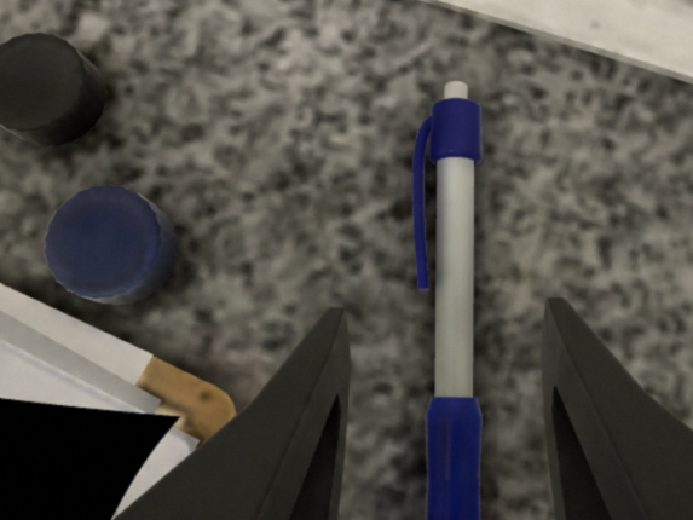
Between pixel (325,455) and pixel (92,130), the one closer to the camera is pixel (325,455).
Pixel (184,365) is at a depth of 0.184 m.
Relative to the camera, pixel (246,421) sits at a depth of 0.097 m.
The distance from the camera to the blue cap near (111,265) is 0.176 m.
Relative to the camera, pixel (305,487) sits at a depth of 0.121 m.
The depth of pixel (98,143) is 0.196 m.
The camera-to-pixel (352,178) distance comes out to 0.187 m.
